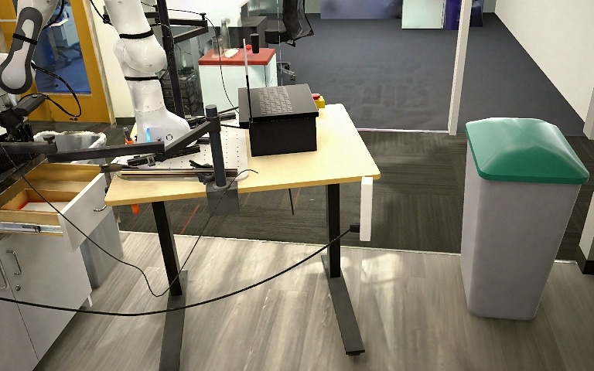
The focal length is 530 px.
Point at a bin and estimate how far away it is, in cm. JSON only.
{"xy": [517, 195], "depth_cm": 205.3}
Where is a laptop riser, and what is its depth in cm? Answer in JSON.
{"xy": [280, 137], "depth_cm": 188.8}
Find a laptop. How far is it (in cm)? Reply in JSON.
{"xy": [266, 103], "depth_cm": 194.8}
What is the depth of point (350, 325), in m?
2.246
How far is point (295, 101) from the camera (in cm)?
195.0
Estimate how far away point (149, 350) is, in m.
2.302
